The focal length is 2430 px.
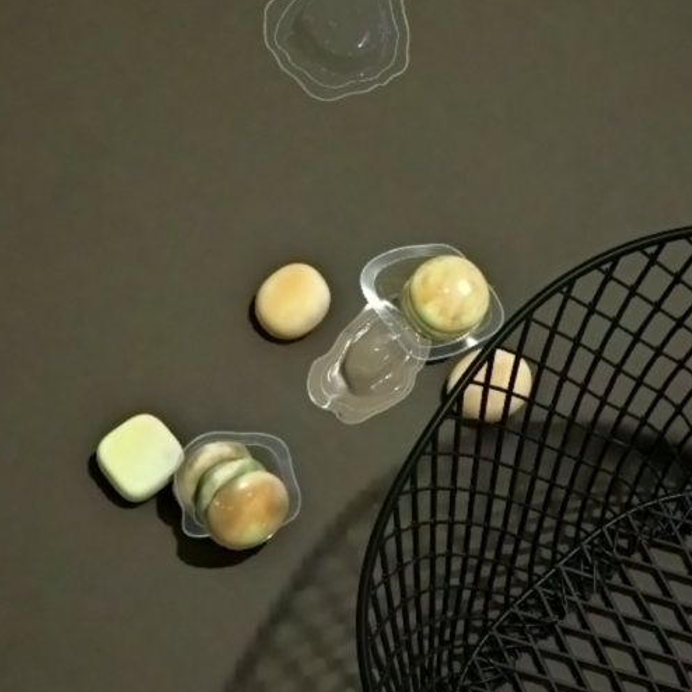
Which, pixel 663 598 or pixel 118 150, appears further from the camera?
pixel 118 150

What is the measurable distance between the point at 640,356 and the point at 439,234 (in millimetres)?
74

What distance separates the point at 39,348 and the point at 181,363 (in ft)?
0.144

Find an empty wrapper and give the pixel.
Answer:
(367, 350)

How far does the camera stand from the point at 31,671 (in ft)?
2.269

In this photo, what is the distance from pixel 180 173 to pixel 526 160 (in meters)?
0.110

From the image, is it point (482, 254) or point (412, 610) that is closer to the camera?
point (412, 610)

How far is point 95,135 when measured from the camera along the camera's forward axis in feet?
2.551

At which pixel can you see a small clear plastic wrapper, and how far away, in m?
[342, 39], 0.774 m

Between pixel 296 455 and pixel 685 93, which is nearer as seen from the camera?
pixel 296 455

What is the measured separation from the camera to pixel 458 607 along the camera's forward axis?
667 mm

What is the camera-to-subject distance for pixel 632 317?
2.440 feet

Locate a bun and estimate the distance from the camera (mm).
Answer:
(299, 296), 735 mm

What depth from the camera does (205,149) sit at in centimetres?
77.5

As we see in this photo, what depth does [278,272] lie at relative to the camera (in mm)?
741

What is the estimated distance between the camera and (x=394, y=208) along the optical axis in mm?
763

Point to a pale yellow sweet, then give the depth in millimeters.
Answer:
(135,441), 714 millimeters

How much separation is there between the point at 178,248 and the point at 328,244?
4.7 centimetres

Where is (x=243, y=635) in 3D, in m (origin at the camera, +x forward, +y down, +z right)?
(0.696, 0.083, -0.029)

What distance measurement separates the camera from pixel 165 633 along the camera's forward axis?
69.7 centimetres

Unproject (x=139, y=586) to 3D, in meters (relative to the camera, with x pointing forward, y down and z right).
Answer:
(0.704, 0.070, -0.060)
